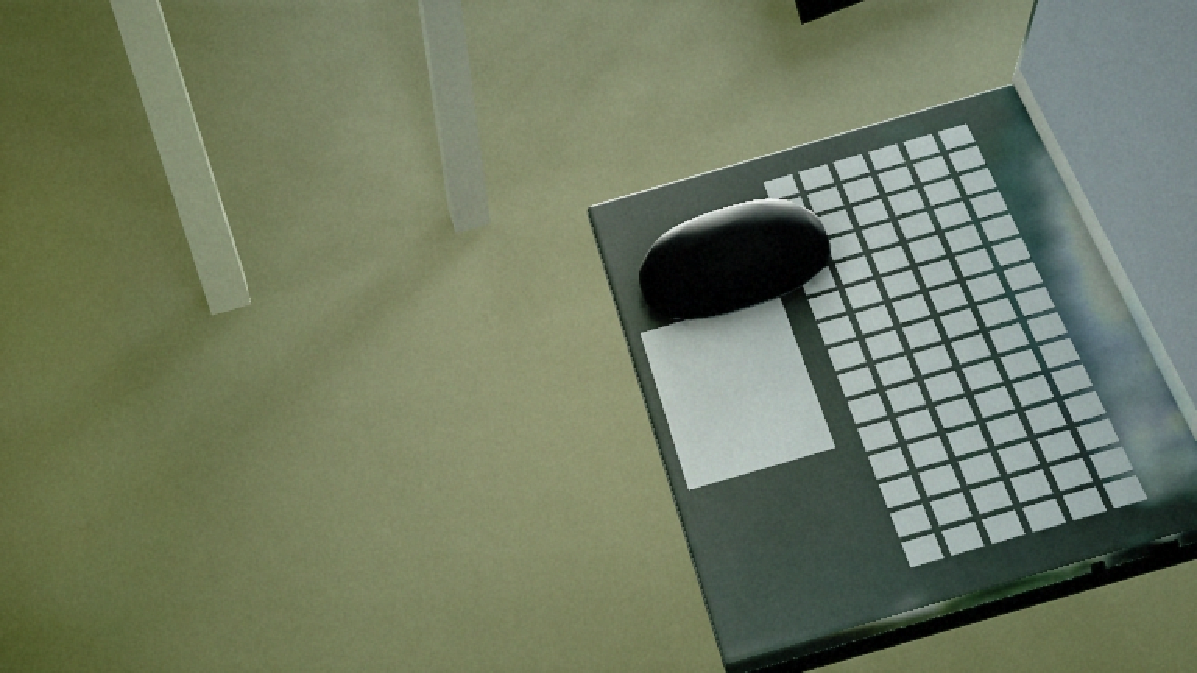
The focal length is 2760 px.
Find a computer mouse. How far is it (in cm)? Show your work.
Pixel: (672, 278)
Opposite edges: (640, 289), (824, 228)
Size in the image = √((824 − 640)² + (289 − 228)²) = 194 px
True size ≈ 9.4 cm
Distance = focal length × true size / size in the image = 2760 × 9.4 / 194 = 133.7 cm
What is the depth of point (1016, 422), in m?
1.252
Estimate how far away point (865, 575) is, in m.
1.208
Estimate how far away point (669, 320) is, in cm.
134.9
